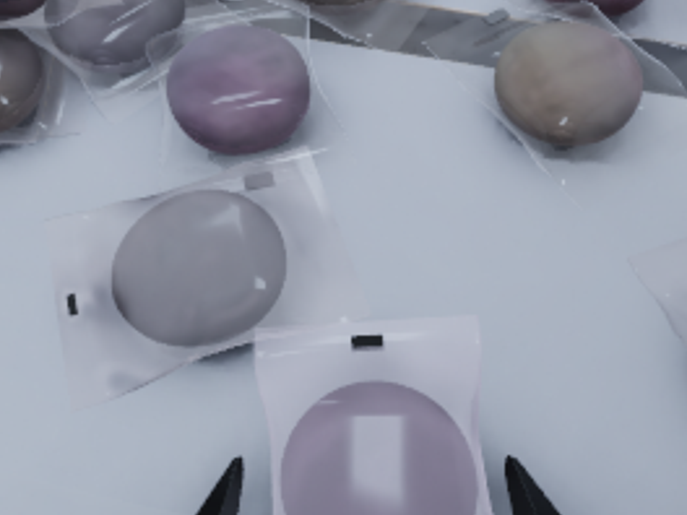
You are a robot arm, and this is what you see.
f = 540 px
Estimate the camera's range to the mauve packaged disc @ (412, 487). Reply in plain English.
The camera is 11.2 centimeters from the mauve packaged disc @ (412, 487).
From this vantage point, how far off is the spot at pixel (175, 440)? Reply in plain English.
Somewhere near 13.9 centimeters.
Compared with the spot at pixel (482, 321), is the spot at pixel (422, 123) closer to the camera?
no
